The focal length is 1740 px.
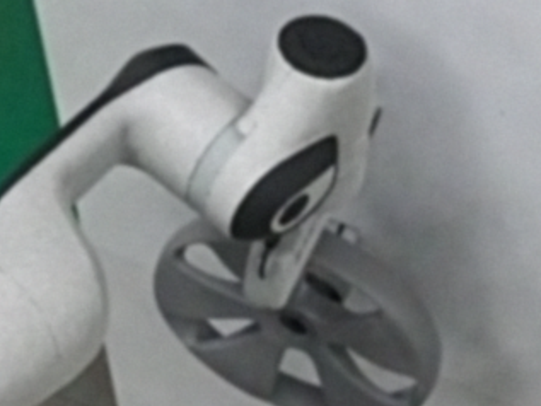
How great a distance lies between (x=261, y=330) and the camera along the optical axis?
1.71m

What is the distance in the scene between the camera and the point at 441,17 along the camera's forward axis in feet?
4.74

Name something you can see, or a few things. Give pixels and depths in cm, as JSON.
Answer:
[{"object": "gray wheel", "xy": [403, 330], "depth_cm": 158.2}]

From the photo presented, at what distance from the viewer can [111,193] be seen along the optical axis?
1.89 metres

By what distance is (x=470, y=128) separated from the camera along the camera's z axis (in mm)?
1539

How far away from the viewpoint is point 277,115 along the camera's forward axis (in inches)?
51.83

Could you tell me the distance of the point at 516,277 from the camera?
1682 millimetres

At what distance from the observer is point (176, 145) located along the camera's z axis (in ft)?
4.37

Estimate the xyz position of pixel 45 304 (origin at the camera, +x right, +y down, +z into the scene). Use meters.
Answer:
(-0.150, 0.067, 1.155)

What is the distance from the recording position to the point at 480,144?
1550 mm

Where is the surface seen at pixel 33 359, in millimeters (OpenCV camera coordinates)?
(-157, 103, 1144)
